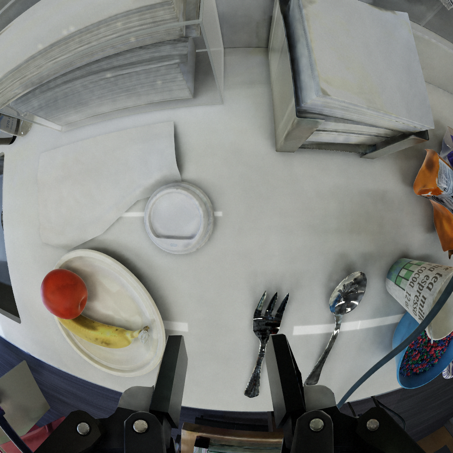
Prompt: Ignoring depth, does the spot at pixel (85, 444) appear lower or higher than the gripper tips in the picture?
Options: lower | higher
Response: lower

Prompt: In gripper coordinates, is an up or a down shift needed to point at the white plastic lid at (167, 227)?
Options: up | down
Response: down

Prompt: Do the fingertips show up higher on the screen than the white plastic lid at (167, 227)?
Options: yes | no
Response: no

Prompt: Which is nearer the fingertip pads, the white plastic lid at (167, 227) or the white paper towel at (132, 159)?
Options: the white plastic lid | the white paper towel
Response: the white plastic lid

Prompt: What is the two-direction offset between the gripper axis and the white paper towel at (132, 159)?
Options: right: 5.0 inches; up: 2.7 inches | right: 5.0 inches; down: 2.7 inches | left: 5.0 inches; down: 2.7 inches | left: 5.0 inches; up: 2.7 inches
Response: left: 5.0 inches; up: 2.7 inches

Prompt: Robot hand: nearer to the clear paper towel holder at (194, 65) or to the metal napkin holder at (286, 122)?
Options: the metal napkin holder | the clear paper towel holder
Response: the metal napkin holder

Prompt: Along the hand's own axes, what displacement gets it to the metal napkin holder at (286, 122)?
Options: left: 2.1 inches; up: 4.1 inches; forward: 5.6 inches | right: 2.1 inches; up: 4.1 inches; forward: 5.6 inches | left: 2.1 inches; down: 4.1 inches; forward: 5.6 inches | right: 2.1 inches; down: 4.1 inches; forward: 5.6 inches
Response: right: 2.1 inches; up: 4.1 inches; forward: 5.6 inches

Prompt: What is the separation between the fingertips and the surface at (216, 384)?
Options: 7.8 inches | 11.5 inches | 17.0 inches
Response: 11.5 inches

